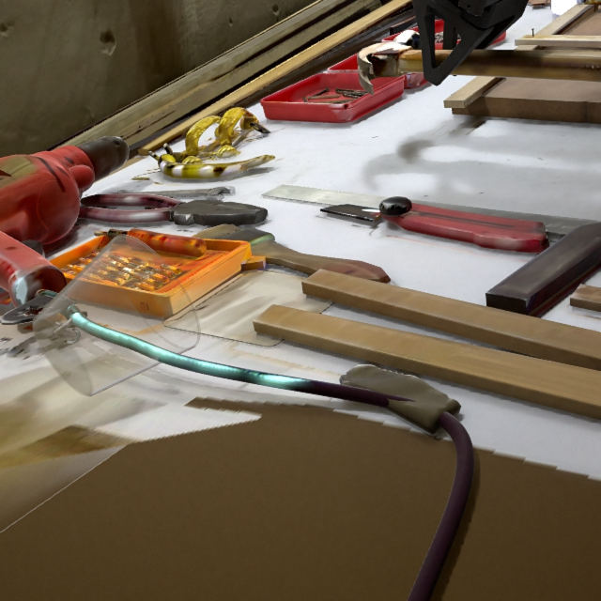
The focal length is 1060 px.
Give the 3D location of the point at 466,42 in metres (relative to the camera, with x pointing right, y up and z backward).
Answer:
(0.129, 0.201, -0.826)

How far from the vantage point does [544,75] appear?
814 millimetres

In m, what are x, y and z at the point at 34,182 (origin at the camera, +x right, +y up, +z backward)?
(-0.207, 0.091, -0.823)

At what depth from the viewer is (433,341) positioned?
0.577 metres

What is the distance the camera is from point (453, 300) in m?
0.621

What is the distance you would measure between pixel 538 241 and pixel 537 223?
0.091 ft

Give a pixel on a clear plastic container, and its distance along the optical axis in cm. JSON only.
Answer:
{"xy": [111, 294], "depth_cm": 57.9}

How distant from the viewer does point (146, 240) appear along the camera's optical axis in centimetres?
77.3

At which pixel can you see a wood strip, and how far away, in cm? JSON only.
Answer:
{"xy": [370, 340], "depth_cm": 59.1}

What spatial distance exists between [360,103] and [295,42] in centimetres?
38.2

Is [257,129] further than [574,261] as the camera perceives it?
Yes

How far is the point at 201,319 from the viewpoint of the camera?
2.205 ft

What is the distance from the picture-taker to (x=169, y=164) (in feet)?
3.159

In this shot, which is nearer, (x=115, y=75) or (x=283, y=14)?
(x=115, y=75)

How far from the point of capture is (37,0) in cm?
102.5

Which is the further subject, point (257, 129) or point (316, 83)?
point (316, 83)

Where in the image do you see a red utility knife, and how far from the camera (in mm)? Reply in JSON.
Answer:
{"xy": [449, 229], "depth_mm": 729}

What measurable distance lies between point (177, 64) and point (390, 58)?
38.1 cm

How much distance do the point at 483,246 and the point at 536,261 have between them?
2.48 inches

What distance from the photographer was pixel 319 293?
26.32 inches
